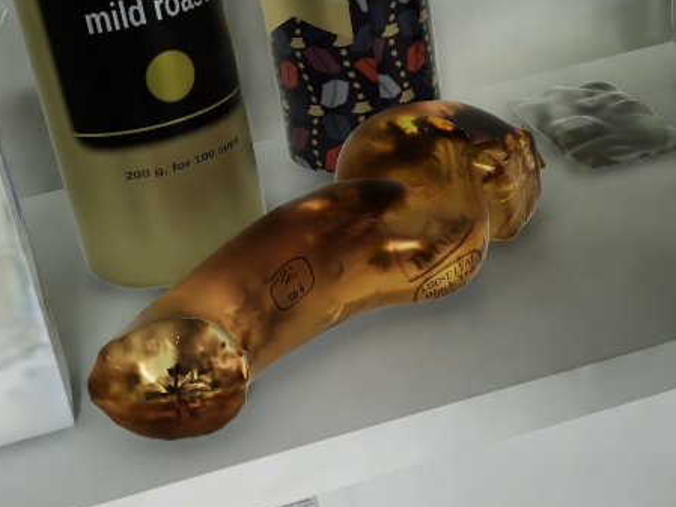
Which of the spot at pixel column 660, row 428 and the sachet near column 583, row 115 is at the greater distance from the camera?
The spot at pixel column 660, row 428
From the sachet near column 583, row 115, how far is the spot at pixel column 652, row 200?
Roughly 0.087 m
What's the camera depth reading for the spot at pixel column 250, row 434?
Roughly 0.359 m
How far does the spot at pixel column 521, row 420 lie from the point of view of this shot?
Roughly 0.365 m
